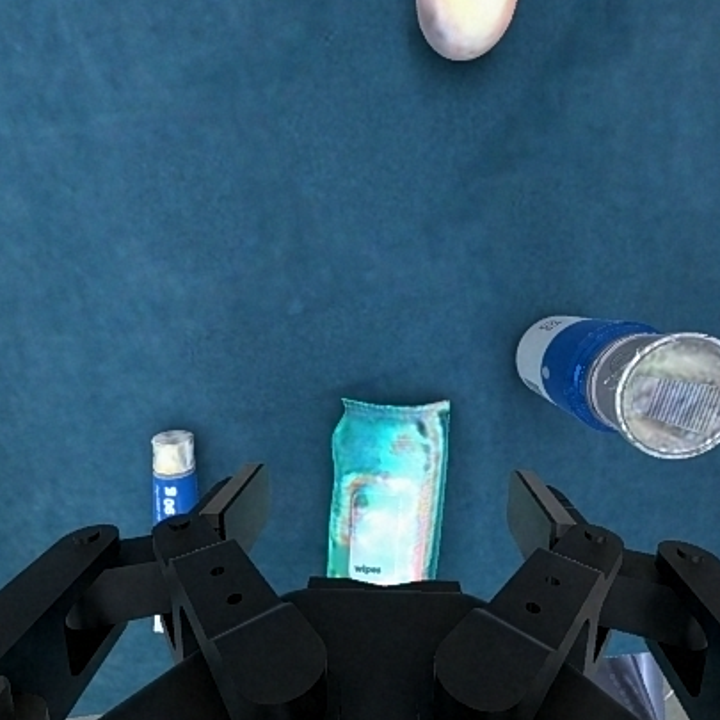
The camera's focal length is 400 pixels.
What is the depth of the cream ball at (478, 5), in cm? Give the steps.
Real size ≈ 6.1 cm
Opposite edges: (416, 5), (515, 5)
Apparent size = 515 - 416 = 99 px
Depth = focal length · real size / apparent size = 400 · 6.1 / 99 = 24.6 cm
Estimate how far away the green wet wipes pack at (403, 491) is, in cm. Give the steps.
Real size ≈ 8.8 cm
Opposite edges: (334, 489), (444, 493)
Apparent size = √((444 - 334)² + (493 - 489)²) = 110 px
Depth = focal length · real size / apparent size = 400 · 8.8 / 110 = 32.0 cm
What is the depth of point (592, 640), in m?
0.080
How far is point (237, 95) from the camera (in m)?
0.300
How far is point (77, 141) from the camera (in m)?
0.307
